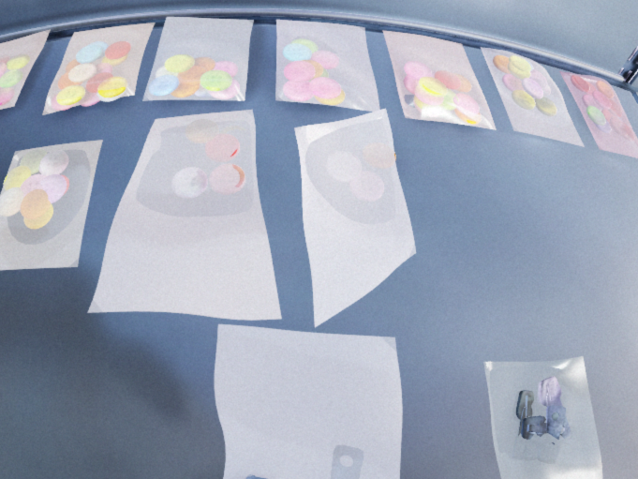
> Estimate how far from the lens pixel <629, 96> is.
26.0 centimetres.
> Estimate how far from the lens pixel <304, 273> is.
16.0 centimetres.
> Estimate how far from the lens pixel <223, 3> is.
22.9 centimetres.
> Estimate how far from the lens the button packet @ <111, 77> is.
18.3 centimetres.
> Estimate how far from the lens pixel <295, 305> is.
15.4 centimetres.
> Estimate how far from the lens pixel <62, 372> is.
12.9 centimetres.
